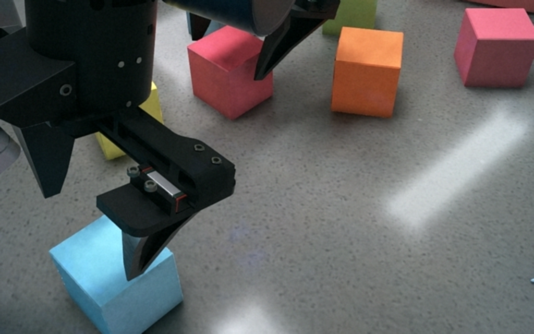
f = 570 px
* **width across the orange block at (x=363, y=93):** 6 centimetres
